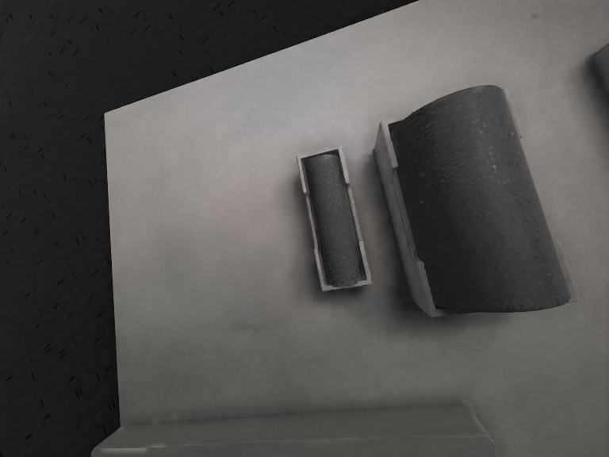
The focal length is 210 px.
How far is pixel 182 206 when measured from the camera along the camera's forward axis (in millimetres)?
107

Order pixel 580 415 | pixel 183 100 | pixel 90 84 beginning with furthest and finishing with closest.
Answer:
pixel 90 84
pixel 183 100
pixel 580 415

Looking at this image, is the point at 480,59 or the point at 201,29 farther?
the point at 201,29

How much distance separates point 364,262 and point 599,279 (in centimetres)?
8.0

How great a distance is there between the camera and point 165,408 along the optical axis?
9.8 cm

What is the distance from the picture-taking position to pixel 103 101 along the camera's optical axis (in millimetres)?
136

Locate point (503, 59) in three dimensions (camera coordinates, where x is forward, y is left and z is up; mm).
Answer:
(85, -80, 68)

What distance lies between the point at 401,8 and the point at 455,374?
0.510ft

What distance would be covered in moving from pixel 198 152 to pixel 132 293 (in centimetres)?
8.0

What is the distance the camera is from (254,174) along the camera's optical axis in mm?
101

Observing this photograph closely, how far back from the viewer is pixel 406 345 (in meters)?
0.08

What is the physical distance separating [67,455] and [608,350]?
0.815 ft

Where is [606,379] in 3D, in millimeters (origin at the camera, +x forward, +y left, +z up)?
(69, -99, -50)

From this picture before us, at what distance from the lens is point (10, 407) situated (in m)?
0.12

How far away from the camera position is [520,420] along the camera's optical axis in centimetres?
7.3

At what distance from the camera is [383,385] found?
82 millimetres

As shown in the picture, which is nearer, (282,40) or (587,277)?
(587,277)
